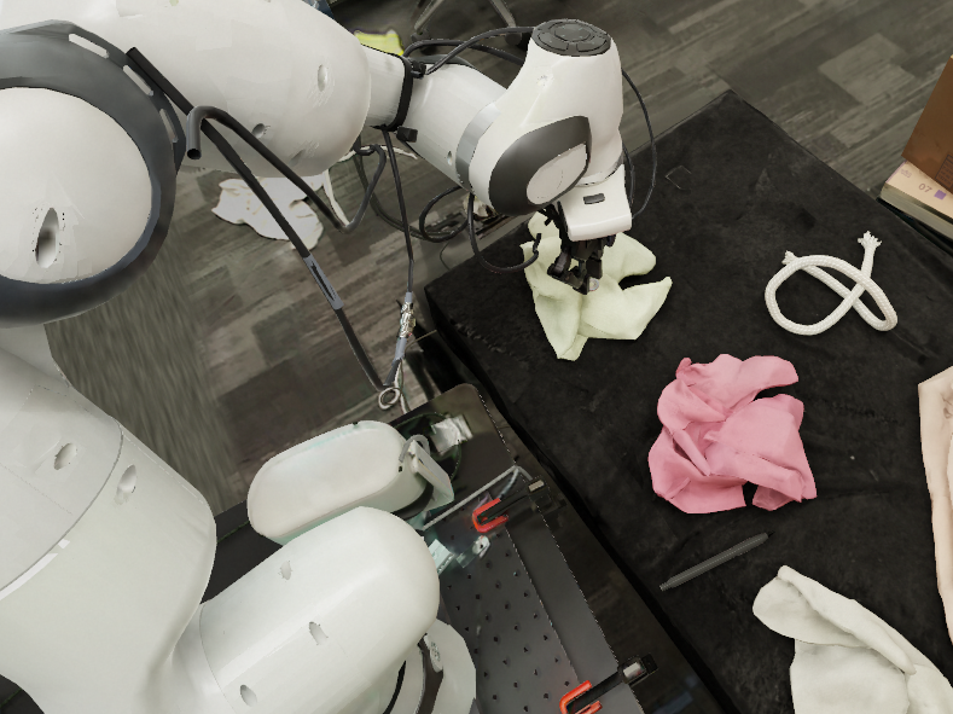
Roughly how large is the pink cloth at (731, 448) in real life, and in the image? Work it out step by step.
Real span ≈ 19.0 cm
Edge pixels: (728, 354), (733, 508)
Span in the image = √((733 − 728)² + (508 − 354)²) = 154 px
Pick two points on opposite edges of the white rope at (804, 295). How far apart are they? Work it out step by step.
Real span ≈ 13.4 cm
Edge pixels: (765, 304), (874, 281)
Span in the image = √((874 − 765)² + (304 − 281)²) = 111 px
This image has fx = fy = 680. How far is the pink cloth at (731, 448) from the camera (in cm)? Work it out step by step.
Distance from the camera = focal length × real span / span in the image = 680 × 19.0 / 154 = 83.9 cm
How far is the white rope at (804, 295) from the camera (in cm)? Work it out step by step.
Distance from the camera = focal length × real span / span in the image = 680 × 13.4 / 111 = 82.1 cm
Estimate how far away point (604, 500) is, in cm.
82.6
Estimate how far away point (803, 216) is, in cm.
100.1
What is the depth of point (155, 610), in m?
0.328
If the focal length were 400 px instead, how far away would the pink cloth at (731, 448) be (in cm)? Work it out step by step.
Distance from the camera = focal length × real span / span in the image = 400 × 19.0 / 154 = 49.4 cm
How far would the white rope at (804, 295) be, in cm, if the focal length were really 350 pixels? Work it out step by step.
Distance from the camera = focal length × real span / span in the image = 350 × 13.4 / 111 = 42.3 cm
